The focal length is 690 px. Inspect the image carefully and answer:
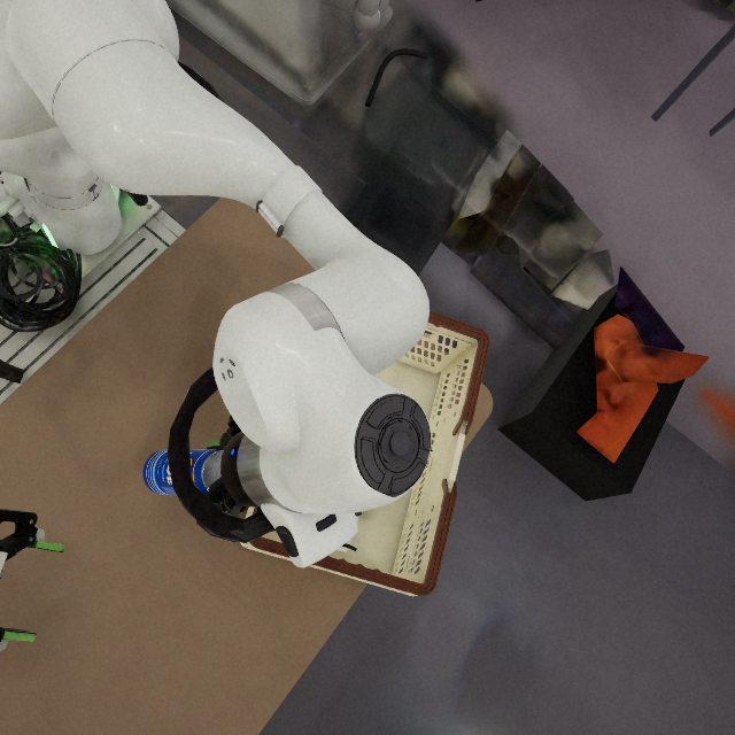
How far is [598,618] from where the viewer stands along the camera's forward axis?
2082 millimetres

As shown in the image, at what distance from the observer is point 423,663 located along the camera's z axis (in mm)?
1929

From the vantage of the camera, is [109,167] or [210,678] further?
[210,678]

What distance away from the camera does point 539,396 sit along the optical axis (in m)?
2.008

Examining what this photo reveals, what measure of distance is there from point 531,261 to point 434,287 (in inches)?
13.04

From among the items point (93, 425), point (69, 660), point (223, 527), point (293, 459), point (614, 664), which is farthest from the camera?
point (614, 664)

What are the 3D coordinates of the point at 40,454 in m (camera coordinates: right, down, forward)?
(-0.484, 0.129, 1.025)

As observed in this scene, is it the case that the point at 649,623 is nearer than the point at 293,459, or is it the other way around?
the point at 293,459

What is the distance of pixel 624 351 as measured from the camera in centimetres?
195.9

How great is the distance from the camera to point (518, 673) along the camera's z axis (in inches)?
78.01

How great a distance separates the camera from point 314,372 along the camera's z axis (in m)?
0.473

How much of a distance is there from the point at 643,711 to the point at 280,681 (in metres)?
1.494

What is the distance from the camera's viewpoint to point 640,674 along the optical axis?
2.063 meters

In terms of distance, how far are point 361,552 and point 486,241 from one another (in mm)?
1413

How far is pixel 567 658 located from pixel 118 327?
163.2 cm

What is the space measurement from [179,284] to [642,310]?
144.2 centimetres

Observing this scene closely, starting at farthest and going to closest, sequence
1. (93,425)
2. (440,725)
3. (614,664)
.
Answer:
(614,664) → (440,725) → (93,425)

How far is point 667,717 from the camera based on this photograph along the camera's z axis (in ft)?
6.715

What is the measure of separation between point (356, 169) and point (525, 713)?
175.3 cm

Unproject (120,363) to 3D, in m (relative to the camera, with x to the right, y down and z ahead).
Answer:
(-0.389, -0.006, 1.087)

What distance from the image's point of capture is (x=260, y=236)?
120.2 cm

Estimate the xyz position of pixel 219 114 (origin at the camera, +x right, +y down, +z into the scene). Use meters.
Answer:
(-0.117, -0.201, 0.547)
